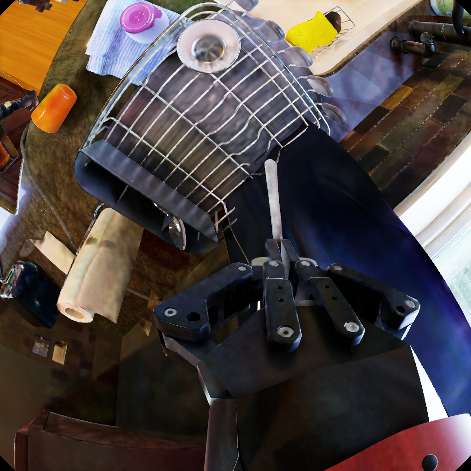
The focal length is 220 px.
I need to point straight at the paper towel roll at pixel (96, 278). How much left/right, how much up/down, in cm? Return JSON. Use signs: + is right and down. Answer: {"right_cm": -29.6, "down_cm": 13.3}
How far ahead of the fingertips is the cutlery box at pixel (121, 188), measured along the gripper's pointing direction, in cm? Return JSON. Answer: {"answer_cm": 22.1}
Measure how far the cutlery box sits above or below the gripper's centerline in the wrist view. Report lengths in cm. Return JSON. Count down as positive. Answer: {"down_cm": -1.9}
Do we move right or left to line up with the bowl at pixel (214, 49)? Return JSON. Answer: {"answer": "left"}
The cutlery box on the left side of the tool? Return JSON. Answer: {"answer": true}
